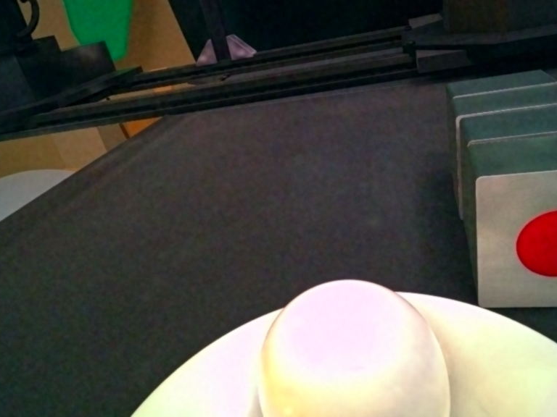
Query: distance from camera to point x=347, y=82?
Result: The camera is 0.374 m from point x=347, y=82.
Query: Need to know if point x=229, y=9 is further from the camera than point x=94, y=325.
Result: yes
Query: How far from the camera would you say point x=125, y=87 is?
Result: 0.613 m, roughly.
